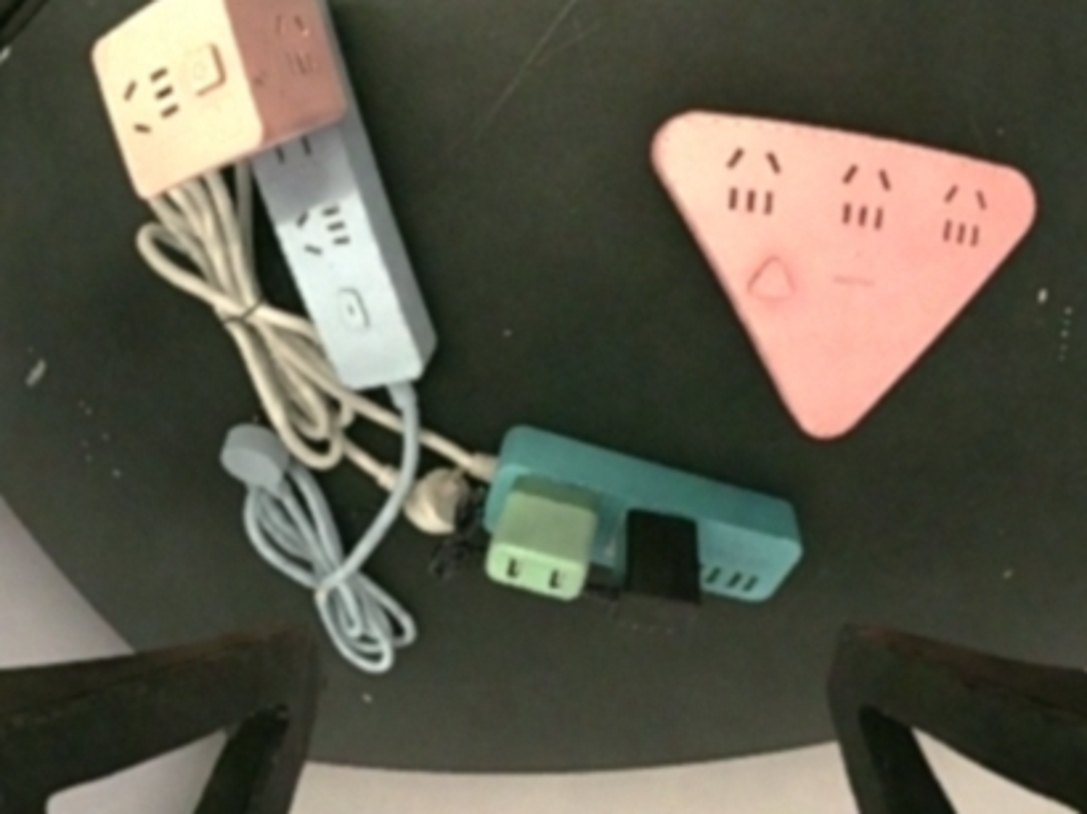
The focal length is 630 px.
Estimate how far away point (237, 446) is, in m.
0.28
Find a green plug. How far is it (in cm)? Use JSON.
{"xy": [552, 560], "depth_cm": 24.6}
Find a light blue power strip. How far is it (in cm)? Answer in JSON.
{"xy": [393, 324], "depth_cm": 25.1}
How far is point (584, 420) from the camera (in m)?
0.30
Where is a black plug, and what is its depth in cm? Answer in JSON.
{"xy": [669, 571], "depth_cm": 26.0}
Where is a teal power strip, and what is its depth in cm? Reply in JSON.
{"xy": [762, 531], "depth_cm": 29.3}
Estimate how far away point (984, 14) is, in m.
0.18
